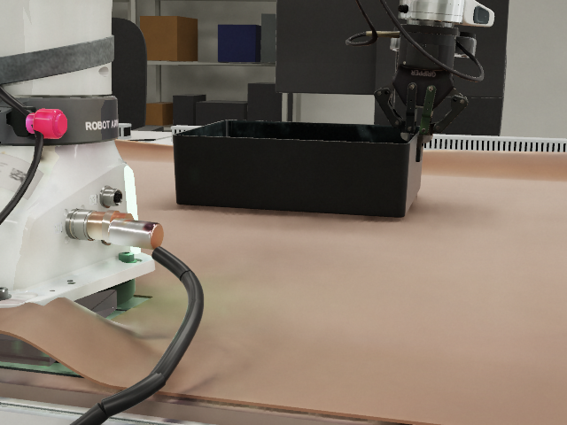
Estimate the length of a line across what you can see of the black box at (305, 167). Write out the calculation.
Physical span ≈ 33.9 cm
Opposite edges: (173, 163), (421, 172)
Span in the image = √((421 − 173)² + (172 − 163)²) = 248 px
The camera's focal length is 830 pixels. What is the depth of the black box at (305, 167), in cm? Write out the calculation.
Distance from the camera = focal length × physical span ÷ span in the image = 830 × 33.9 ÷ 248 = 113.5 cm
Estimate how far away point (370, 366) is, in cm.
54.1
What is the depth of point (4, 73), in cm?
61.6
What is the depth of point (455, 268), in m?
0.806
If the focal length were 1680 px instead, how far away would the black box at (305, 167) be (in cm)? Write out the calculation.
Distance from the camera = focal length × physical span ÷ span in the image = 1680 × 33.9 ÷ 248 = 229.6 cm
